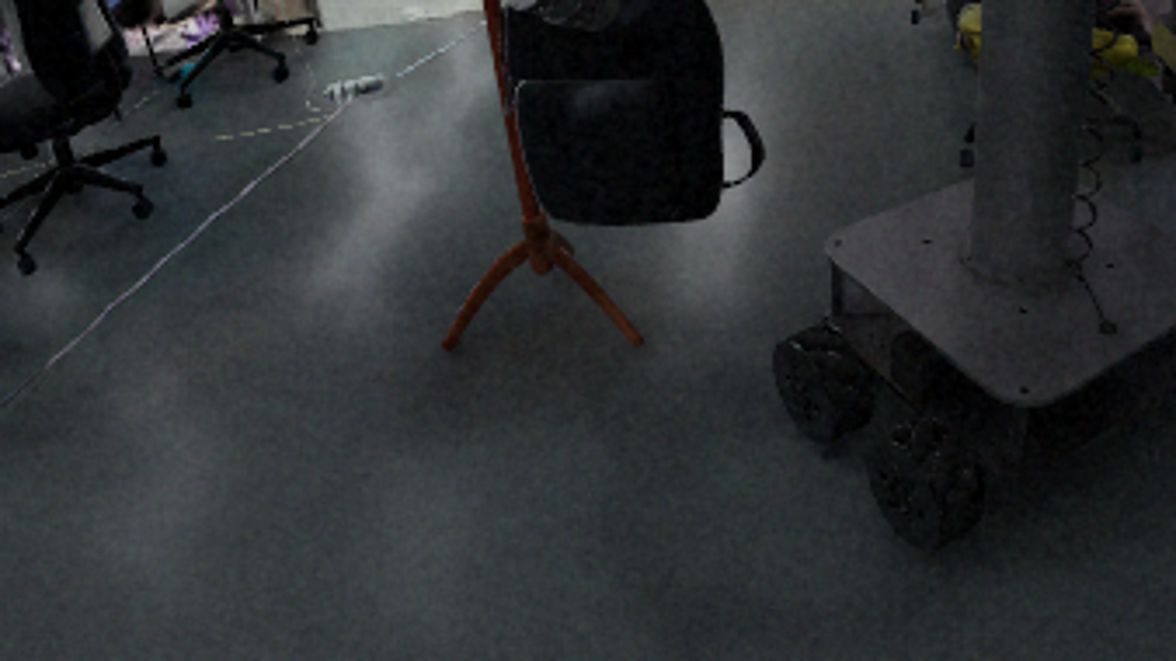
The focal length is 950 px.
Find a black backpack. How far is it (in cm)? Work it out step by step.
Position in the image: (655, 126)
Opposite edges: (518, 130), (723, 50)
Span in the image = sqrt((723 - 518)^2 + (130 - 50)^2) = 220 px
Real span ≈ 31.4 cm
Depth = focal length * real span / span in the image = 950 * 31.4 / 220 = 135.6 cm
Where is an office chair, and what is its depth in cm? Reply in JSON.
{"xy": [64, 78], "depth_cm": 212.7}
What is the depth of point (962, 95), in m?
2.584
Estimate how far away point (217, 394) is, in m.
1.708
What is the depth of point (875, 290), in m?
1.359
